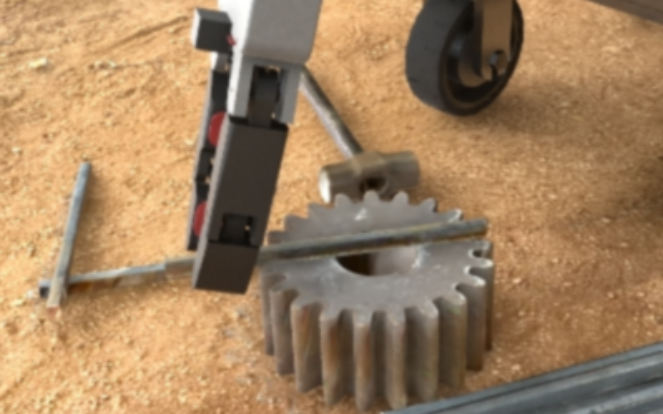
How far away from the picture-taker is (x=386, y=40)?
1.424m

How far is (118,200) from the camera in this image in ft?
3.772

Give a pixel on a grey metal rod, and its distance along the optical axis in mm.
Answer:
(293, 250), 918 mm

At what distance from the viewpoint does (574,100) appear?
128.8cm

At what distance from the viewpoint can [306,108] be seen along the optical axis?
1290mm

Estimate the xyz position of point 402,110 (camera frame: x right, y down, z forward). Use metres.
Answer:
(0.075, -0.102, 1.282)

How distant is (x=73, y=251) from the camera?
105.3 centimetres

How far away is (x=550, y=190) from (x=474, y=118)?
0.152 meters

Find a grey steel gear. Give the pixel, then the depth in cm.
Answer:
(417,295), 88.3 cm

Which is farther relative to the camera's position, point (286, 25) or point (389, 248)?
point (389, 248)

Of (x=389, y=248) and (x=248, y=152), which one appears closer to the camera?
(x=248, y=152)

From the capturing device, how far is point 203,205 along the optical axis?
929mm

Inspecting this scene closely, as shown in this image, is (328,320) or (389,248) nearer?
(328,320)

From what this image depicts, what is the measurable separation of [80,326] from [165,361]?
88 millimetres

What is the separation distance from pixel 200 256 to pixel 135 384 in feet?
0.434

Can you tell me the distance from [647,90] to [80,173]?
0.597 m

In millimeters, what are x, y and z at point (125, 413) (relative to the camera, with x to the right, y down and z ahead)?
(-153, 153, 904)

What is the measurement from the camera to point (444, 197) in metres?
1.139

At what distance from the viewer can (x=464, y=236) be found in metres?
0.939
